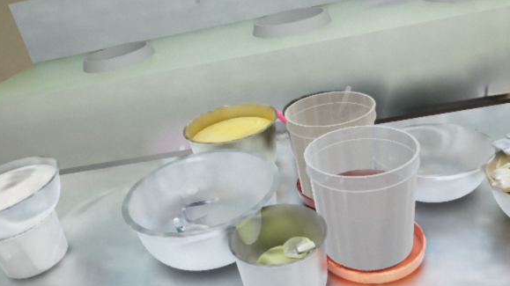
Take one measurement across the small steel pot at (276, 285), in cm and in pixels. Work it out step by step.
Real size: about 11.6 cm
Edges: (234, 256), (326, 256)
Apparent size = 326 - 234 = 92 px
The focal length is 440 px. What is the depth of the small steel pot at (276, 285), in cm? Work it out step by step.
Depth = focal length * real size / apparent size = 440 * 11.6 / 92 = 55.5 cm
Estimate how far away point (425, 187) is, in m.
0.64
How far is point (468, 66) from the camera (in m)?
1.98
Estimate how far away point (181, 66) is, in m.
2.11
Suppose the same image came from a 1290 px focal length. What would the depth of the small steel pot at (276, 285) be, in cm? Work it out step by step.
Depth = focal length * real size / apparent size = 1290 * 11.6 / 92 = 162.7 cm
